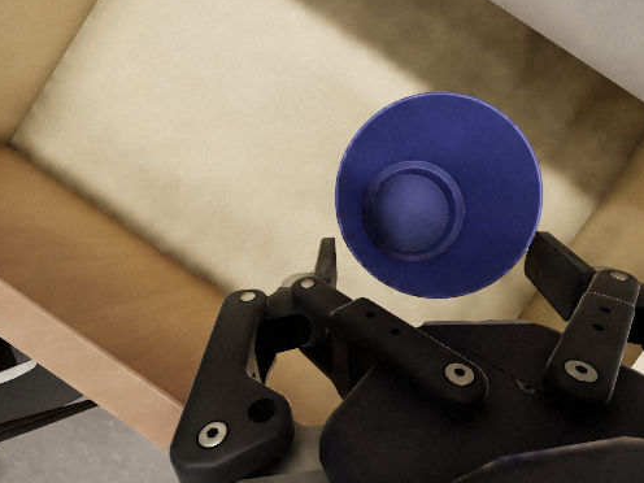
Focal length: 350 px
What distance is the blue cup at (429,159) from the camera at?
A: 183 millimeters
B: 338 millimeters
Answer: A
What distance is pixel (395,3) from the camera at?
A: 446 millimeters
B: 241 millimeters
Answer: B
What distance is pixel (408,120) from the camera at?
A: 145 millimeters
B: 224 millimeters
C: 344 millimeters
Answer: A
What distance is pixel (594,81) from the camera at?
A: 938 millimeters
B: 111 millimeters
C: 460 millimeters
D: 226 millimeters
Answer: D
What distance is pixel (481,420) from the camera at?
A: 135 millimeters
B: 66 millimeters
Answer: B
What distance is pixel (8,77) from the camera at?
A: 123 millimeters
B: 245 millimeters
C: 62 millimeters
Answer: B
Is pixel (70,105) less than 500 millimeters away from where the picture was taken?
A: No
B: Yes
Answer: B
